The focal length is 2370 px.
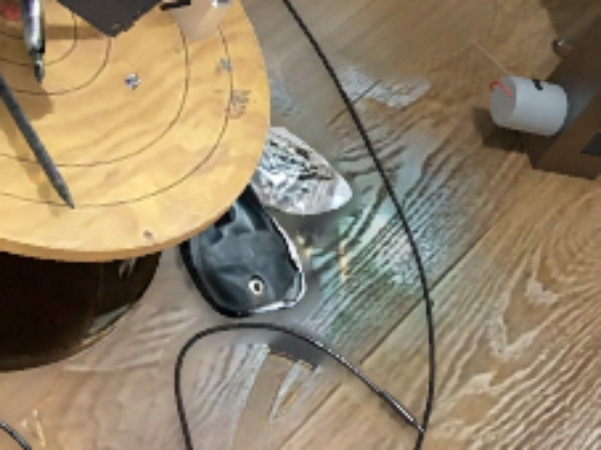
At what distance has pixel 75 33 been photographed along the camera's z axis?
1466 millimetres

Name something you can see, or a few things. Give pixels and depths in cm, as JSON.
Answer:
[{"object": "tufting gun", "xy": [597, 131], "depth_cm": 183.3}]

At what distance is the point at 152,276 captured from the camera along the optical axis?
157.0cm

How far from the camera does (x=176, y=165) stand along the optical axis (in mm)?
1436

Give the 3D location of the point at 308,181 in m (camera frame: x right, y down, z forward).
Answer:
(0.006, -0.031, 1.703)

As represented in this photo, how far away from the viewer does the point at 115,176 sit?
140.6cm

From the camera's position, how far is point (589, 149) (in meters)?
1.894

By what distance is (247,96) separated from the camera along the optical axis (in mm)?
1507

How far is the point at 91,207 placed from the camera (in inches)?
54.35

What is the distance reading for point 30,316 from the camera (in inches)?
59.02
